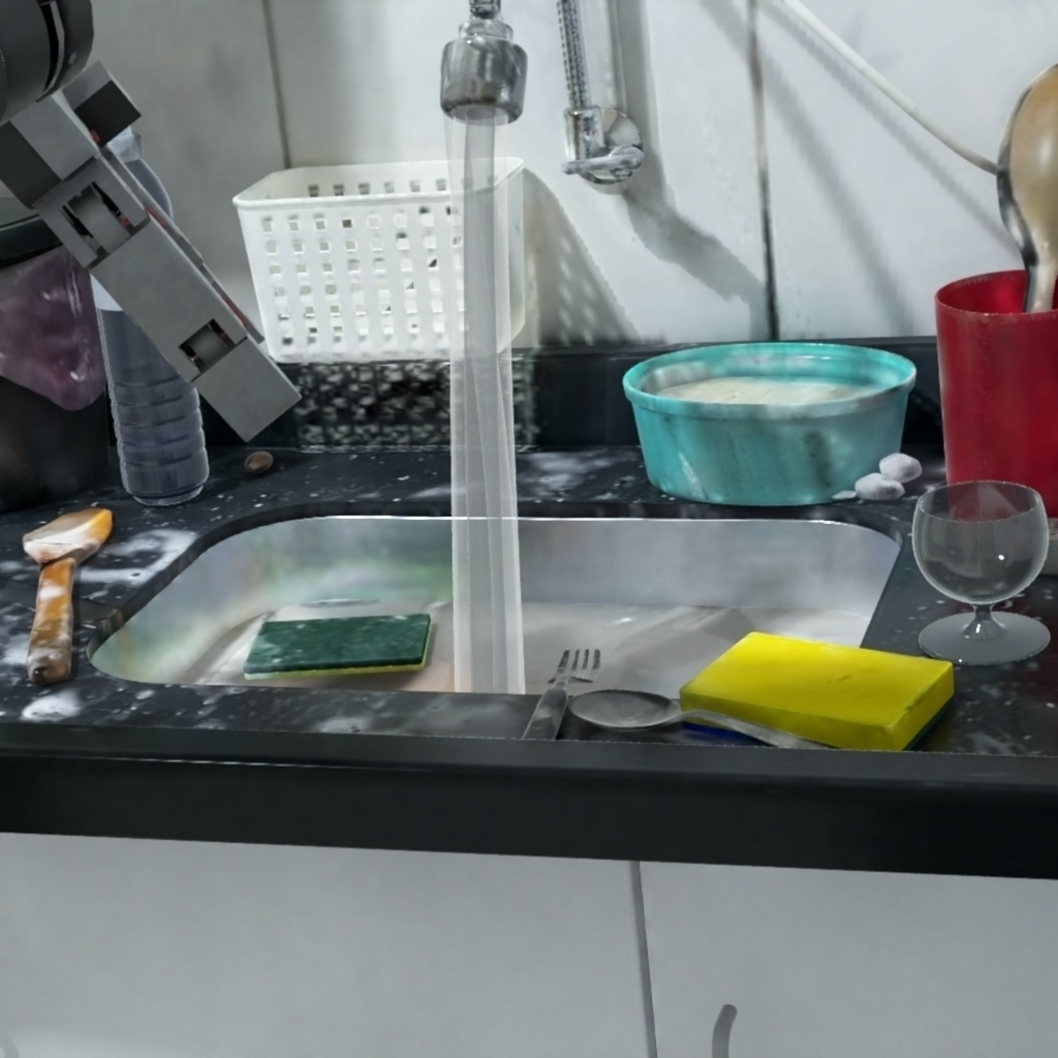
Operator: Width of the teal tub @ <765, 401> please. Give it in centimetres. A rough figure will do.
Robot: About 15 cm.
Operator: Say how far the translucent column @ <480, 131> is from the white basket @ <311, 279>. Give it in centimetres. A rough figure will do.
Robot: About 27 cm.
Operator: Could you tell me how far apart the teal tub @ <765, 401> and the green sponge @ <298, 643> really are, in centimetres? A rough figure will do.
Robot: About 31 cm.
